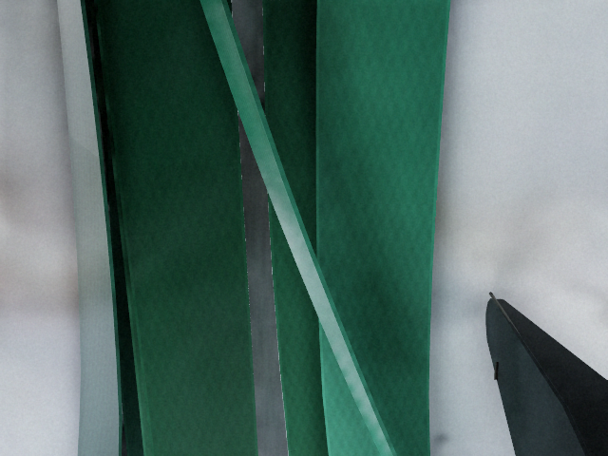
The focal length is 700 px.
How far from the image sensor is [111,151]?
0.09 meters

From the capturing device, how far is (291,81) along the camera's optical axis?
9.5 centimetres

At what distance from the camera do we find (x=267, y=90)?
9.5 centimetres

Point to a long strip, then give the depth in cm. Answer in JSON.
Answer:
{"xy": [94, 419], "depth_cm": 11.2}

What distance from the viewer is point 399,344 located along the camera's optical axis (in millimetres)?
103

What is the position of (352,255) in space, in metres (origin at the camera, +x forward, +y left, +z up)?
(0.097, -0.007, -0.004)

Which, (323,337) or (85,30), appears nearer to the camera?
(85,30)

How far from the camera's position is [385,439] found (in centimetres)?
8.7

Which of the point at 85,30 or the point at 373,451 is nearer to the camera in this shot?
the point at 85,30

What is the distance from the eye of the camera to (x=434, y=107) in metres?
0.09

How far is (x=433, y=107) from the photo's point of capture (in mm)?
89

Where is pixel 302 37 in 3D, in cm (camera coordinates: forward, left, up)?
(9.4, 0.0, 2.6)

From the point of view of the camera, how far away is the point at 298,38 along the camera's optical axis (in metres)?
0.09

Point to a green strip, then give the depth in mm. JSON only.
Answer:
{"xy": [269, 159], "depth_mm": 75}

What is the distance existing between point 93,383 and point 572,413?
0.234ft

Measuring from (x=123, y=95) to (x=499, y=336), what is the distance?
2.47 inches

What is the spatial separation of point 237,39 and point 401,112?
0.03 metres

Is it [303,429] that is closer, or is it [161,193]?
[161,193]
